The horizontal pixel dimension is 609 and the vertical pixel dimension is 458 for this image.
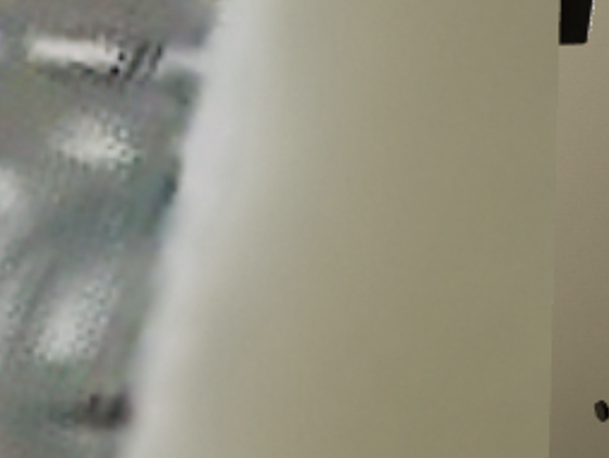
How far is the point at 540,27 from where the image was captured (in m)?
0.160

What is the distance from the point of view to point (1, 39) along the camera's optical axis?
157 mm

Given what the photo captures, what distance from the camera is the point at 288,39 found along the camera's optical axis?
0.159 metres

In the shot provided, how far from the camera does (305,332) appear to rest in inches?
6.42

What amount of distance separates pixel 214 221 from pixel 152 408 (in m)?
0.024

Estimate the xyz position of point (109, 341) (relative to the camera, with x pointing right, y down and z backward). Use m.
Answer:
(-0.023, 0.013, -0.162)

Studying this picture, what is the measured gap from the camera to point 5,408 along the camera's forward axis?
0.163 metres

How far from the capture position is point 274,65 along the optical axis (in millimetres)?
159

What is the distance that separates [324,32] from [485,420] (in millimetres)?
50

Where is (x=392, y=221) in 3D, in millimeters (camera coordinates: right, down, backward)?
(10, -1, -162)

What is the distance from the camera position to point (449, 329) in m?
0.164

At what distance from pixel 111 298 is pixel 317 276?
2.5 centimetres

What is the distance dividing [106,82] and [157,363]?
0.034m

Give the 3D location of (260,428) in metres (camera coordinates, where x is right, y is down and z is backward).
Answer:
(-0.005, 0.024, -0.164)

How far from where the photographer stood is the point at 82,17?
15.7 cm

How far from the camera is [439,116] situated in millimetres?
161

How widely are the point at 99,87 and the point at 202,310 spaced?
0.029 metres
